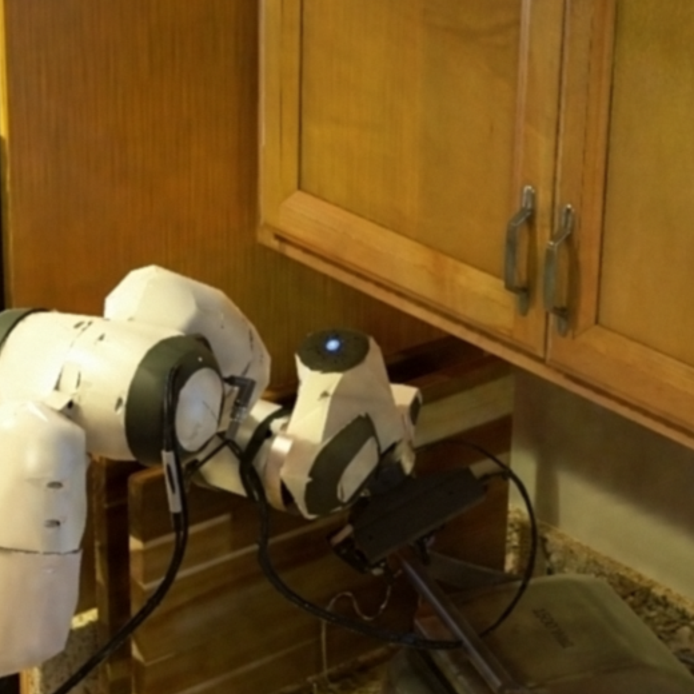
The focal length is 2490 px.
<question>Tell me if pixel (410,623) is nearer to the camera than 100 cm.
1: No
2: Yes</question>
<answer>1: No</answer>
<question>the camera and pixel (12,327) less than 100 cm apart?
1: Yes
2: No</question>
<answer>2: No</answer>
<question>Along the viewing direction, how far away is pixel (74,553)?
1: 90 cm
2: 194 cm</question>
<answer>2: 194 cm</answer>
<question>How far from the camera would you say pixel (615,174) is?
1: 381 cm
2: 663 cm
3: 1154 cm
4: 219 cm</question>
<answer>4: 219 cm</answer>
